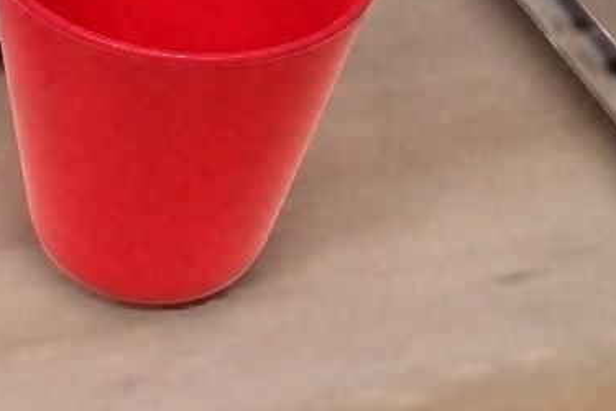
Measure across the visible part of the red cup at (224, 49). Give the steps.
Physical span ~ 6.8 cm
Edge pixels: (8, 89), (359, 25)
Span in pixels = sqrt((359 - 8)**2 + (89 - 25)**2) = 357 px
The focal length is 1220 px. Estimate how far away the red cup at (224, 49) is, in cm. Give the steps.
Depth = focal length * physical span / span in pixels = 1220 * 6.8 / 357 = 23.2 cm
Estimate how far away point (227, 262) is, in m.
0.258
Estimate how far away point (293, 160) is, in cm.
24.4
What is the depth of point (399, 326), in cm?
27.0
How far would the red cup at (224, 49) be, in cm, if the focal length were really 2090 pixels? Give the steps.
Depth = focal length * physical span / span in pixels = 2090 * 6.8 / 357 = 39.8 cm
